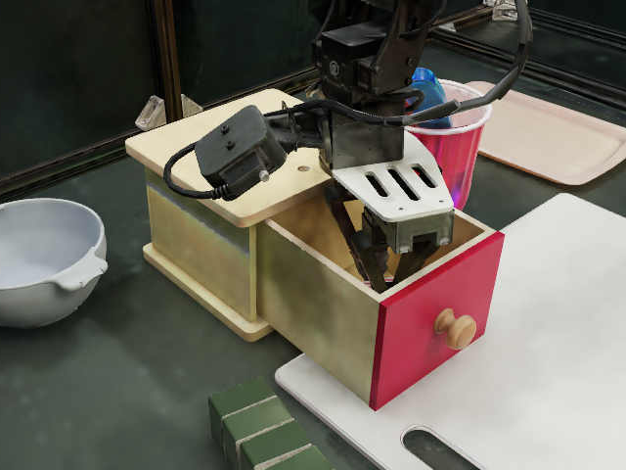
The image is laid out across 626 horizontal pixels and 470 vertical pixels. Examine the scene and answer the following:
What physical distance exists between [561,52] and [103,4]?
61.8cm

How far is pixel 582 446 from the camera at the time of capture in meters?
0.48

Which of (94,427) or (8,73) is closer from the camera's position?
(94,427)

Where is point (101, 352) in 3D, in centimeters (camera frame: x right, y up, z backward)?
(-15.2, -8.5, -56.1)

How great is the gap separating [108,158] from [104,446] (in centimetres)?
37.6

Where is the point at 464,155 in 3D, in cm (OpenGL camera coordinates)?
(12.4, 6.5, -64.1)

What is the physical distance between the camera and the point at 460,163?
644mm

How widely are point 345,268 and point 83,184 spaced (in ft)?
0.96

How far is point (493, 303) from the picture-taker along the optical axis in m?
0.60

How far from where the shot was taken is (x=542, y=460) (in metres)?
0.47

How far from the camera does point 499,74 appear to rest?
0.99 m

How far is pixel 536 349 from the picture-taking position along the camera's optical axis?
557 mm

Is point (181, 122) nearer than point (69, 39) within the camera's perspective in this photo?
Yes

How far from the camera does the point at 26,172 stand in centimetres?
74.6

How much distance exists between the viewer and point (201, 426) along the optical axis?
50.4 centimetres

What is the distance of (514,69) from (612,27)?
824 millimetres

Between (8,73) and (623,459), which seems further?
(8,73)
